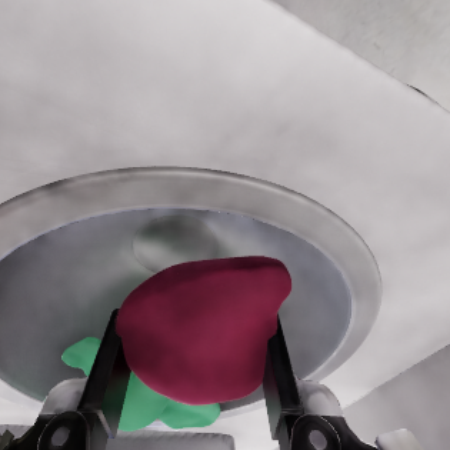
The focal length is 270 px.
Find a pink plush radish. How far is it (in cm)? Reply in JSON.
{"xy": [206, 323], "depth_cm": 8.7}
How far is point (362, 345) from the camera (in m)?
0.122
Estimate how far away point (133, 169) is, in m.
0.062
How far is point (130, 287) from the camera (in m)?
0.169
